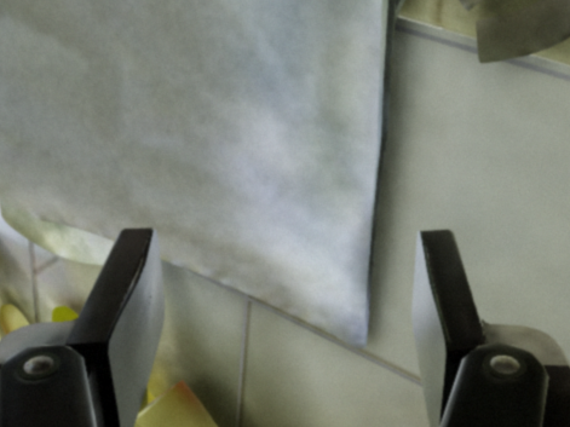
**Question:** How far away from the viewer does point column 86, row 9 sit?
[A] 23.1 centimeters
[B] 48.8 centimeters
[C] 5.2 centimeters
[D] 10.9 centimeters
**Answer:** [A] 23.1 centimeters

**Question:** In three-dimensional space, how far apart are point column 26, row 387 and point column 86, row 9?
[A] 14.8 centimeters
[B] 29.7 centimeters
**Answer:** [A] 14.8 centimeters

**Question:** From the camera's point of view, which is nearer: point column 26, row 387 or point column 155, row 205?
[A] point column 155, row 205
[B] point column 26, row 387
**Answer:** [B] point column 26, row 387

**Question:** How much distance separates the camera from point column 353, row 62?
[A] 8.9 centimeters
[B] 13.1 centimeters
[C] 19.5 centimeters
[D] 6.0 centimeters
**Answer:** [C] 19.5 centimeters

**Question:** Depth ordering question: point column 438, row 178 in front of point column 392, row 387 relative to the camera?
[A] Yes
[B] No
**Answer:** [A] Yes

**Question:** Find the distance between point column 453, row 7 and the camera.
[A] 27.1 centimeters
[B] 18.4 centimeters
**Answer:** [B] 18.4 centimeters

